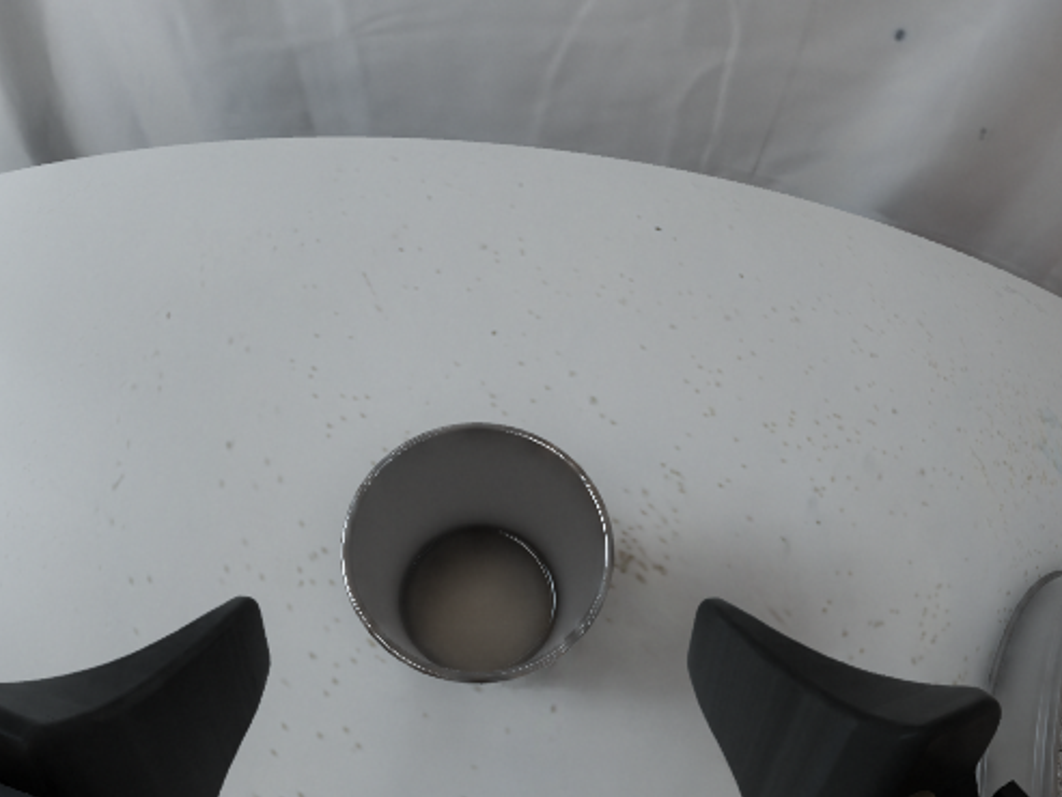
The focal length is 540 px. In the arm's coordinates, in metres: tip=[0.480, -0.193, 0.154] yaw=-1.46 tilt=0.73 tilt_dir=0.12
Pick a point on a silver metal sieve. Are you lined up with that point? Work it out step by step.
Silver metal sieve: at (1052, 614)
Spot straight below the gripper: (480, 666)
Error right in the picture ≈ 0.286 m
Error up in the picture ≈ -0.026 m (measured in the arm's xy plane; from this camera angle, the point appears above the landing spot)
Picture right, in the arm's axes = (cos(yaw), sin(yaw)) = (cos(-1.46), sin(-1.46)) = (0.111, -0.994)
Picture up, in the arm's axes = (-sin(yaw), cos(yaw)) = (0.994, 0.111)
Move = error right × picture right + error up × picture up = 0.286 × (0.111, -0.994) + (-0.026) × (0.994, 0.111) = (0.006, -0.287) m
New position = tip + move = (0.480, -0.193) + (0.006, -0.287) = (0.486, -0.480) m
Distance to move = √(0.006² + (-0.287)²) = 0.287 m
Lined up (within 0.02 m)? 0.287 ≥ 0.02, so no
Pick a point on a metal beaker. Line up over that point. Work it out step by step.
Metal beaker: at (472, 520)
Spot straight below the gripper: (480, 666)
Error right in the picture ≈ -0.004 m
Error up in the picture ≈ 0.057 m
Picture right, in the arm's axes = (cos(yaw), sin(yaw)) = (cos(-1.46), sin(-1.46)) = (0.111, -0.994)
Picture up, in the arm's axes = (-sin(yaw), cos(yaw)) = (0.994, 0.111)
Move = error right × picture right + error up × picture up = -0.004 × (0.111, -0.994) + 0.057 × (0.994, 0.111) = (0.056, 0.010) m
New position = tip + move = (0.480, -0.193) + (0.056, 0.010) = (0.536, -0.183) m
Distance to move = √(0.056² + 0.010²) = 0.057 m
Already lined up (within 0.02 m)? 0.057 ≥ 0.02, so no
